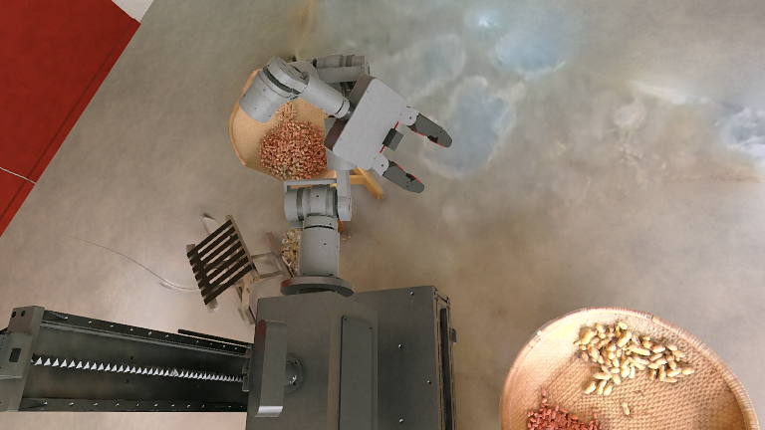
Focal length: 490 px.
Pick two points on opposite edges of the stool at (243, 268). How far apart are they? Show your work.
Physical span: about 37.6 cm
Endpoints: (201, 290), (281, 250)
Apparent span = sqrt((281 - 201)^2 + (290 - 250)^2) = 89 px
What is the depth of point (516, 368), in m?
1.160
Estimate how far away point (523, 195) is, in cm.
176.9
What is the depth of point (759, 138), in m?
1.537
